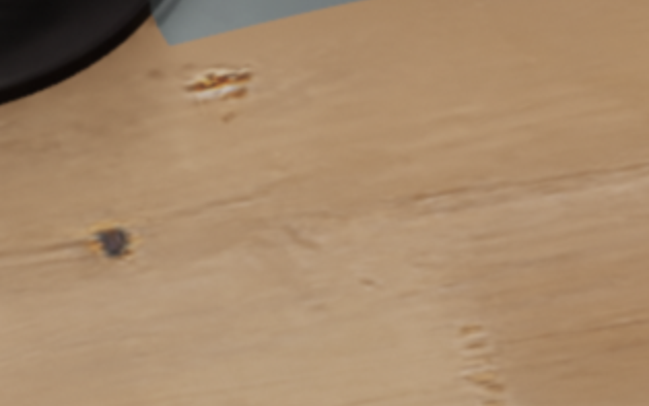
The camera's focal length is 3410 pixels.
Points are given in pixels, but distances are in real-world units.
Tell me the distance between pixel (147, 147) and pixel (56, 42). Use a full sentence.
A straight line from pixel (147, 147) to pixel (56, 42) would be 1.0 inches long.

How much distance separates the camera from pixel (567, 341)? Tell me briefly.
Pixel (567, 341) sits 20.1 inches from the camera.

Could you estimate how far pixel (390, 334) is from the camera? Tell me briefly.
Measured from the camera, pixel (390, 334) is 20.1 inches away.

